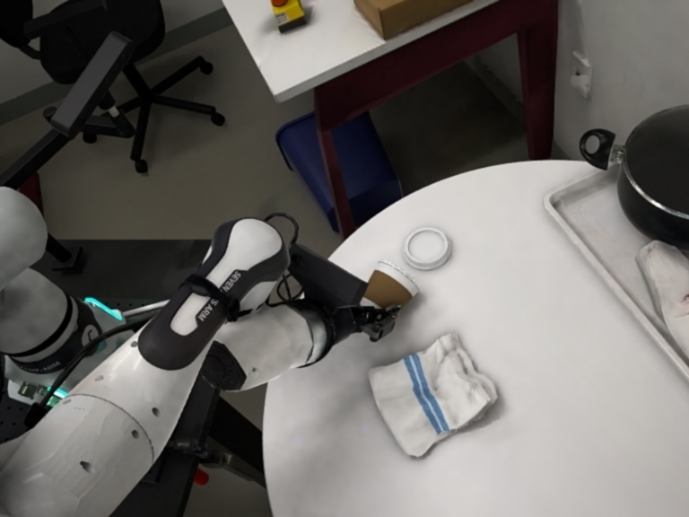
Input: Give an estimate of the distance between point (372, 203) and the black pot seen at (632, 206).
A. 390 millimetres
B. 228 millimetres
C. 668 millimetres
D. 1143 millimetres
Output: D.
Input: What distance separates the black pot seen at (632, 206) from the camera?
A. 4858 millimetres
B. 1630 millimetres
C. 945 millimetres
D. 2814 millimetres
Output: C.
Input: Point (456, 456) is how far from point (329, 293)?
A. 148 millimetres
B. 309 millimetres
Output: B.
